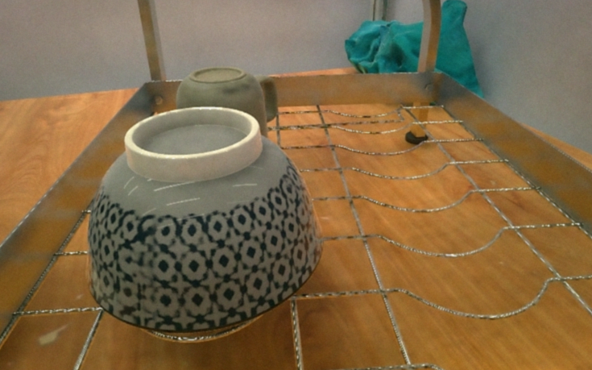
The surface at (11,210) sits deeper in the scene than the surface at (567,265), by 6 centimeters.
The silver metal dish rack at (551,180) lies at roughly 24 centimeters from the camera.
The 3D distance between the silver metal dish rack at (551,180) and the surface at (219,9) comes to 60 centimeters.
